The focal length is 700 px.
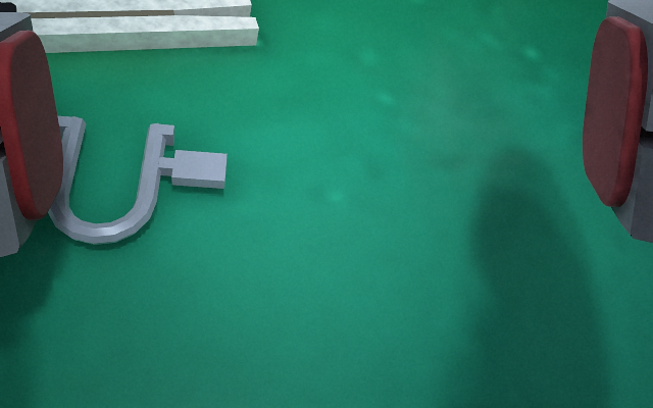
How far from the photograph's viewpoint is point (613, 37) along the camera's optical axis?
0.120 m

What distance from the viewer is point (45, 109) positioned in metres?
0.131

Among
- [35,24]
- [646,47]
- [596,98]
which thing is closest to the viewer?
[646,47]

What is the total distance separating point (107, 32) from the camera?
0.180 meters

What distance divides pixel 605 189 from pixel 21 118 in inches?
3.92

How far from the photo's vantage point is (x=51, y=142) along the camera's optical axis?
13.3 centimetres

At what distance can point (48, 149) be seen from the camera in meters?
0.131

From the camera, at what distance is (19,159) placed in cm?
11.3

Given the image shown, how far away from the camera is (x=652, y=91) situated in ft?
0.350

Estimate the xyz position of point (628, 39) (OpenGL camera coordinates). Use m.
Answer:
(0.048, 0.026, -0.112)

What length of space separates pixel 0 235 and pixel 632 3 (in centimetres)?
12.0

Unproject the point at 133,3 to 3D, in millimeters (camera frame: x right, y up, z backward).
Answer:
(-52, 54, -187)

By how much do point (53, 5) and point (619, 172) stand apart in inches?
5.65

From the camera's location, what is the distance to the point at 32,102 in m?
0.122

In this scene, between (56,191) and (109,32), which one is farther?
(109,32)

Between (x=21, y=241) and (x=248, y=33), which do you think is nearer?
(x=21, y=241)
